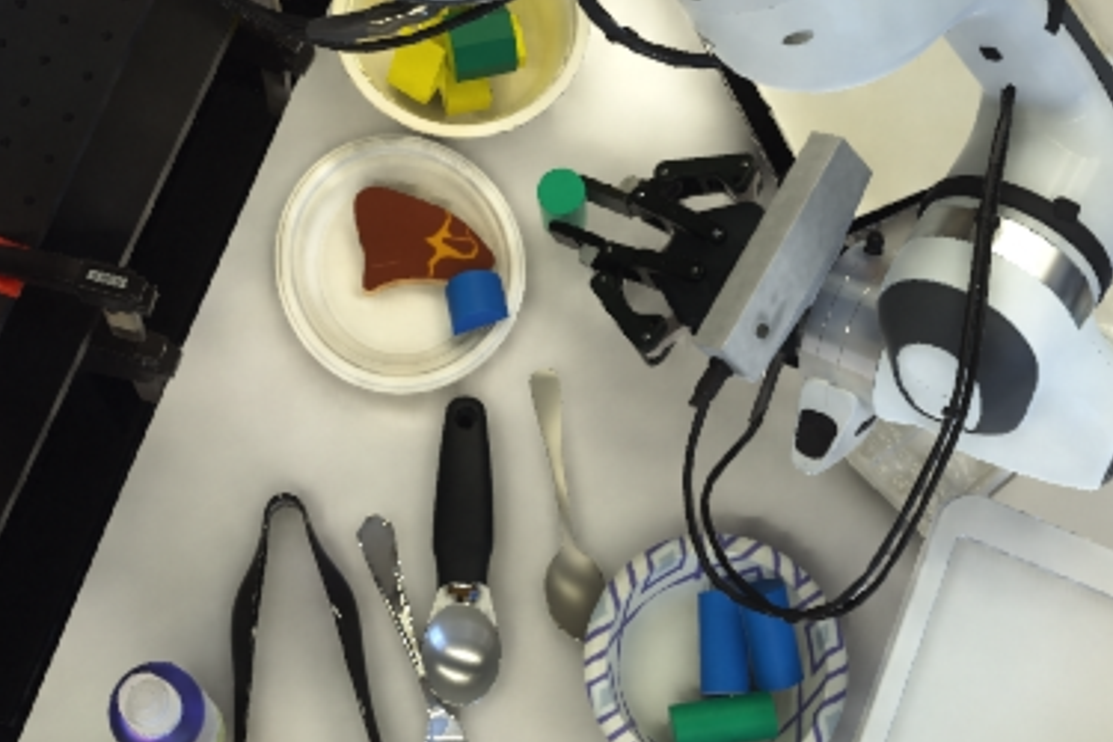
is the brown toy food over 10cm wide
Answer in JSON.
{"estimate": false}

the depth at the white plate near (x=390, y=351)? Give it in cm. Answer in JSON.
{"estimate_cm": 124.0}

